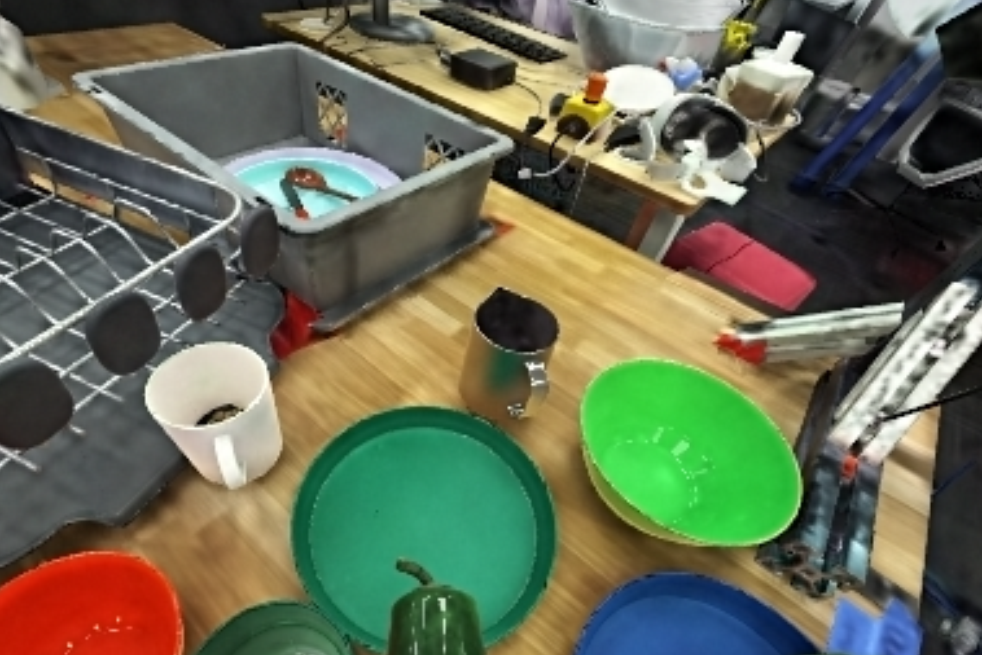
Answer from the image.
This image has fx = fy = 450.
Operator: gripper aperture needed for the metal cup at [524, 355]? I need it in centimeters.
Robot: 6.5
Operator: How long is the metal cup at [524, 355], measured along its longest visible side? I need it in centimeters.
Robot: 10.9
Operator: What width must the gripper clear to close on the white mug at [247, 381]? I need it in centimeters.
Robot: 7.2
